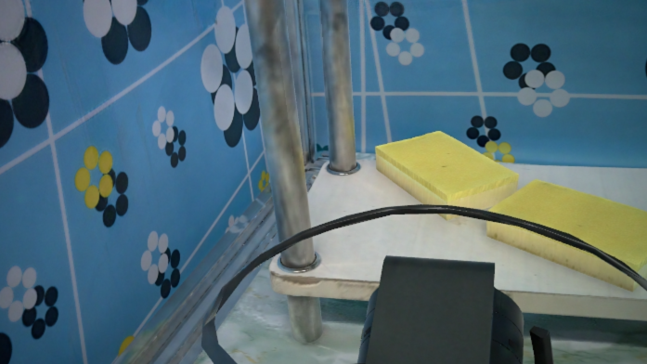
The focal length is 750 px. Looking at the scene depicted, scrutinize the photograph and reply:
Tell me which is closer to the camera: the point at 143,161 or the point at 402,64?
the point at 143,161

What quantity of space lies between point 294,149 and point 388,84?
397mm

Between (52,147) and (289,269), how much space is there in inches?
7.22

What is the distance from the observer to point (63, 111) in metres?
0.520

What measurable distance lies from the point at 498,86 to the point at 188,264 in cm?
39.0

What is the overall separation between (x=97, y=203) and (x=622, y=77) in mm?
547

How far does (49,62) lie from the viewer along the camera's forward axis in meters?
0.503

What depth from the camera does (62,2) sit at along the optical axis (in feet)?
1.677

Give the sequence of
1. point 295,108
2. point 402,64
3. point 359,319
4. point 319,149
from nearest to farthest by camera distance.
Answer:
point 295,108, point 359,319, point 402,64, point 319,149

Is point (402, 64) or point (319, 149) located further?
point (319, 149)

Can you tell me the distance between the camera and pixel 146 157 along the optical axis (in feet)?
2.053

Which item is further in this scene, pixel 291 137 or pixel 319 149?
pixel 319 149

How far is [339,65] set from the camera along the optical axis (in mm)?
623

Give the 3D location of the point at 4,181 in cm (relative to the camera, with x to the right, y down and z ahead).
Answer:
(-20.1, 0.0, 47.0)

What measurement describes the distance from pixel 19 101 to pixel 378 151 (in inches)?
11.89

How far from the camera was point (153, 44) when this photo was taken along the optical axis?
62.4 centimetres

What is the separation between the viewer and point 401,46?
33.16 inches

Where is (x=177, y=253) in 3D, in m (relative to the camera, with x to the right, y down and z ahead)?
(-0.135, 0.066, 0.690)

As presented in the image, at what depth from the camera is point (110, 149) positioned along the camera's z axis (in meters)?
0.577

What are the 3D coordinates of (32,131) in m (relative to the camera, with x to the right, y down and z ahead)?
(-0.191, -0.033, 0.492)

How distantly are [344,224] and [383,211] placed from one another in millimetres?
16

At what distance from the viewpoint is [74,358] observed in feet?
1.814

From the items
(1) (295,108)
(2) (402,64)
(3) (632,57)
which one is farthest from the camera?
(2) (402,64)
